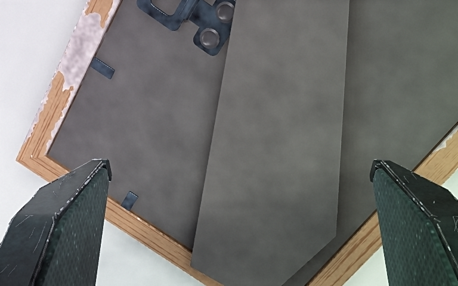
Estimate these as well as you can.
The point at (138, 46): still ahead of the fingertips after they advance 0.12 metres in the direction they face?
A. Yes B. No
B

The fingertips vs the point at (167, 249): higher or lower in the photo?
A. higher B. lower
A

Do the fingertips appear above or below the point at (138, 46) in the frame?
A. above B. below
B

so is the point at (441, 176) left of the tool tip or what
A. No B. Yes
A

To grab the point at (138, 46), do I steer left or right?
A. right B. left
B

